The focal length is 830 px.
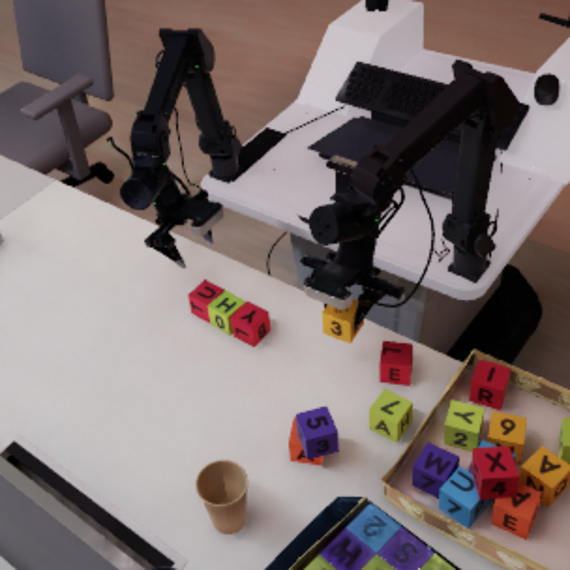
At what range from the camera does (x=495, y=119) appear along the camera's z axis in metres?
1.340

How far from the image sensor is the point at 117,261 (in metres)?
1.723

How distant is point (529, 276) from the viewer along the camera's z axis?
2671 mm

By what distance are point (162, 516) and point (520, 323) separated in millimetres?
1380

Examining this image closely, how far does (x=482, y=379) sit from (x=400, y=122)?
2.632 ft

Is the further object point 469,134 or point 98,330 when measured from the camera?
point 98,330

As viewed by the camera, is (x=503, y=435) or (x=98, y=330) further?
(x=98, y=330)

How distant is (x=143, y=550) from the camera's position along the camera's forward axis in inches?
49.40

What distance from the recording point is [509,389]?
1.427 m

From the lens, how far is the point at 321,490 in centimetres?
131.2

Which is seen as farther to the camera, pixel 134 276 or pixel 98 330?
pixel 134 276

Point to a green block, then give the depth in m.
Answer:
(458, 420), 1.326 m

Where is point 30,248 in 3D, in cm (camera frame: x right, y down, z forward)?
(-55.8, -8.0, 177.4)

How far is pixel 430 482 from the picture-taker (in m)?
1.274

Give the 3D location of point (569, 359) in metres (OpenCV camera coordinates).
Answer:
(0.780, 0.197, 2.429)

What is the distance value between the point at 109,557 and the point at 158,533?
0.414 metres

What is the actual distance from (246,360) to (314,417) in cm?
25.3

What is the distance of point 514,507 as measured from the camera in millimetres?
1219
